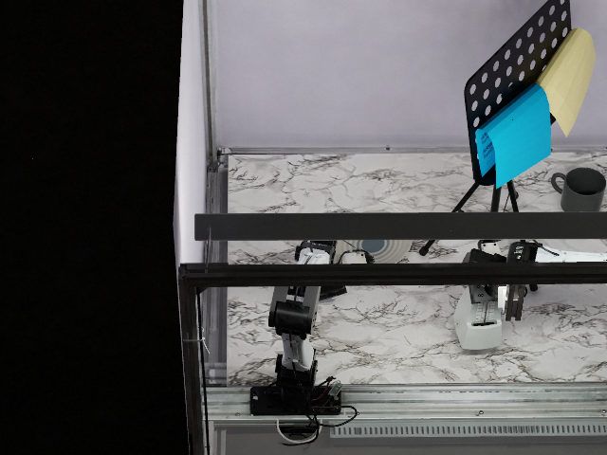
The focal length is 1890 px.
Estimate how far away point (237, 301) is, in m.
4.389
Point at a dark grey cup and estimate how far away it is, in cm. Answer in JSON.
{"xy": [591, 194], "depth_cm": 449.8}
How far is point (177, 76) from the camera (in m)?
5.944
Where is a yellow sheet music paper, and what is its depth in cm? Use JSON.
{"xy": [570, 56], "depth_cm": 412.1}
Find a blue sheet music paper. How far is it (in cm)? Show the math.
Pixel: (513, 140)
Opposite edges: (480, 169), (549, 112)
Size in pixels = sqrt((549 - 480)^2 + (169 - 112)^2) = 89 px
Physical size: about 20.1 cm
Distance from the camera = focal length * physical size / size in pixels = 1890 * 20.1 / 89 = 426.8 cm
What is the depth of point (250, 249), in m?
4.492
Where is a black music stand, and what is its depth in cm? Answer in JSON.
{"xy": [510, 91], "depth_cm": 411.0}
